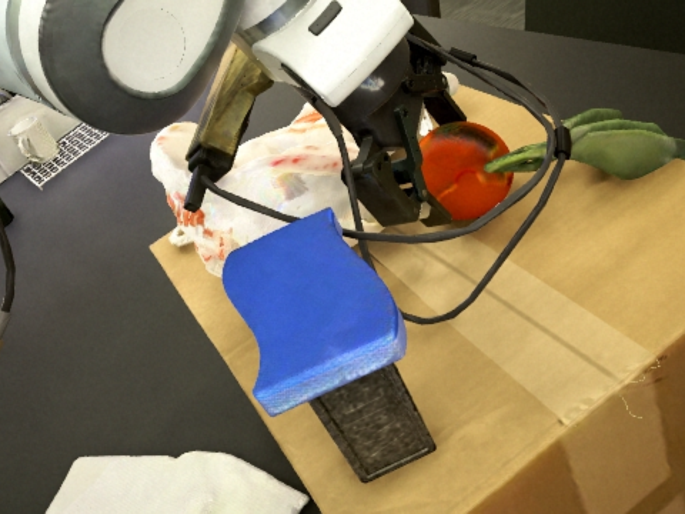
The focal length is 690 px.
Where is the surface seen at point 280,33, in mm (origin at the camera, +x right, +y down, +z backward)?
(-35, -124, -384)

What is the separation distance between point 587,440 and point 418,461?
0.321 ft

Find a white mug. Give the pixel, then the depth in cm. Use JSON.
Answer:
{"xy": [37, 152], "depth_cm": 175.5}

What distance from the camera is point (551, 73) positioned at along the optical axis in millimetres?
1189

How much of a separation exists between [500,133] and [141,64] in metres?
0.393

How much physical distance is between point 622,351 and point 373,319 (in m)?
0.191

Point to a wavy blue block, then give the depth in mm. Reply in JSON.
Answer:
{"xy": [291, 286], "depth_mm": 342}

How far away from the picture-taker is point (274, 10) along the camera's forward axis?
37.3cm

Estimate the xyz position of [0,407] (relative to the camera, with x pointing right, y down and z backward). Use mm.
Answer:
(-541, 239, -1078)

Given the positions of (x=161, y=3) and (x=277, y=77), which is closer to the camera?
(x=161, y=3)

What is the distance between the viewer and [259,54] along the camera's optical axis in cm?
39.7

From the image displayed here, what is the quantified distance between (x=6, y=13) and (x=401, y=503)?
0.335 metres

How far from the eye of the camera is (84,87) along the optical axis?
316mm

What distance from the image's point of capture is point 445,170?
0.524 meters

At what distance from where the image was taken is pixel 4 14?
34.1cm

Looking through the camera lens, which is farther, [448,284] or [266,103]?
[266,103]

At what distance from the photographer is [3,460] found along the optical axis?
0.979 meters

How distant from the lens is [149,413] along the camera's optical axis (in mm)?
937

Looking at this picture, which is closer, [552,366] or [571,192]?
[552,366]
